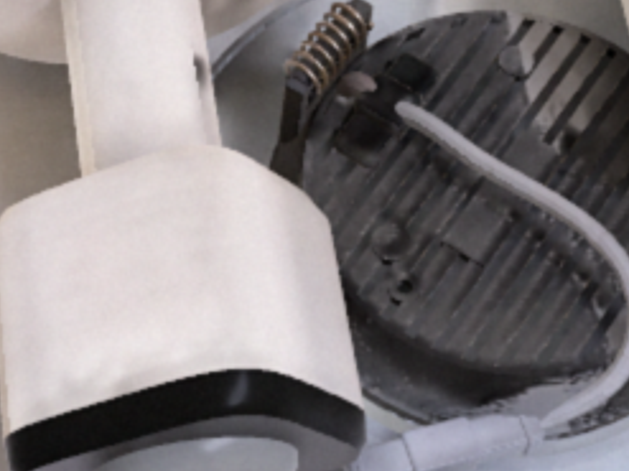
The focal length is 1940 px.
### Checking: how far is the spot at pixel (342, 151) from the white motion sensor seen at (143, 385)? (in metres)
0.07 metres.

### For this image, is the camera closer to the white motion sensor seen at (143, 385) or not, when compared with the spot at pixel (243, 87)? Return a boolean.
True

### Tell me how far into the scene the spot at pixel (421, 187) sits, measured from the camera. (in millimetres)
324 millimetres.

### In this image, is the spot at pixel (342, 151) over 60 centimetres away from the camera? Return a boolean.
False

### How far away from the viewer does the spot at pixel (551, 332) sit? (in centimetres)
31 centimetres.

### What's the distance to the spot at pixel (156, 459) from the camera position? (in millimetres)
278 millimetres.

